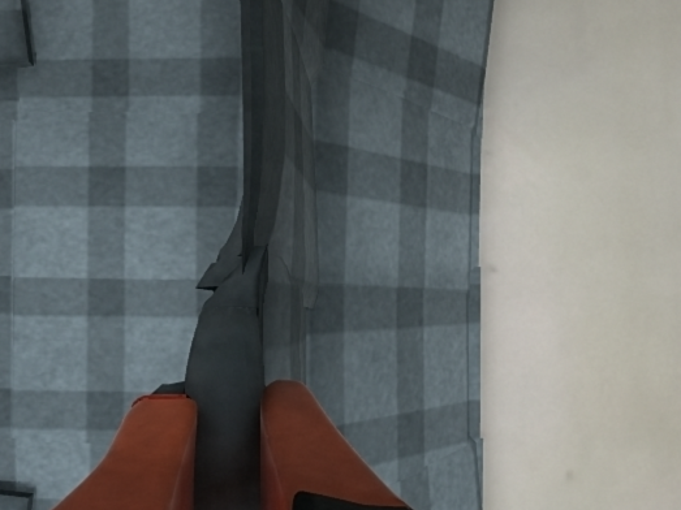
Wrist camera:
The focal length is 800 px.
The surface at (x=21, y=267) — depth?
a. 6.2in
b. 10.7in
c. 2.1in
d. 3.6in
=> b
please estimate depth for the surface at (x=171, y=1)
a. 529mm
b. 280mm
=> b
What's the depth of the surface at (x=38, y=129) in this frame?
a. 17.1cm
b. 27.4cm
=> b
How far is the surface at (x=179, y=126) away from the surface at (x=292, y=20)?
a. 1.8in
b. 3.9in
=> b
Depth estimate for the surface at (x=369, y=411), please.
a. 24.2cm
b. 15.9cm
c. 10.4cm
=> a
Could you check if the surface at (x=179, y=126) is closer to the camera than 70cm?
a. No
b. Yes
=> b
